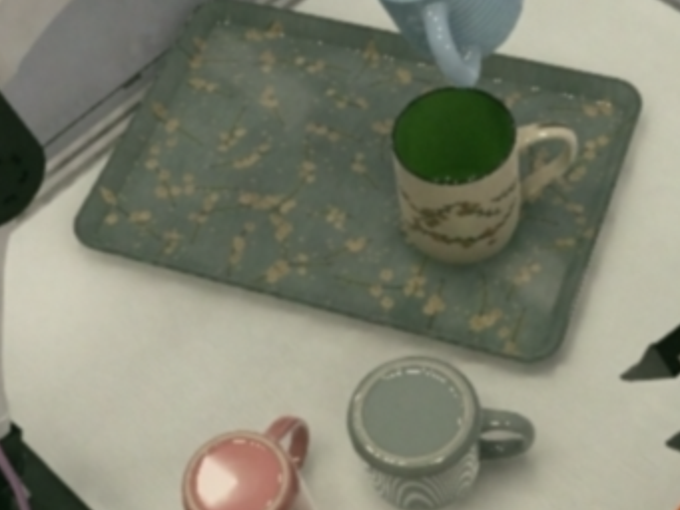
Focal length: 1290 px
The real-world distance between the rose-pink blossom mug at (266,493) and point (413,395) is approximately 13.7cm.
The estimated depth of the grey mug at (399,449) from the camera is 92.4cm.
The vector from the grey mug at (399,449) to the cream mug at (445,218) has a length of 21.0cm.
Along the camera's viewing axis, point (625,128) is 114.7cm out.
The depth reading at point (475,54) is 98.2cm.
